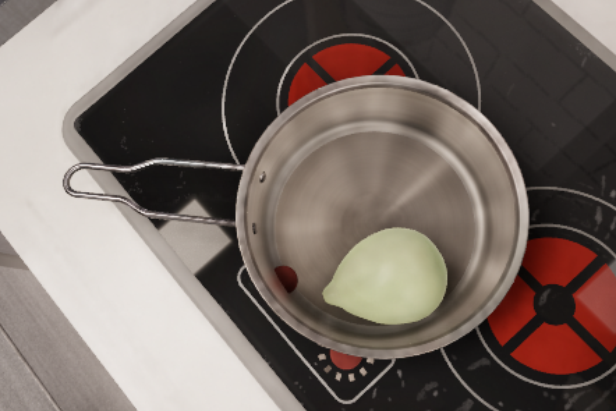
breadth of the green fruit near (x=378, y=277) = 0.035 m.
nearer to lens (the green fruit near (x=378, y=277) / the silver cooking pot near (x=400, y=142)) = The green fruit.
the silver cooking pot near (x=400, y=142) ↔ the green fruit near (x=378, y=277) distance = 0.066 m.
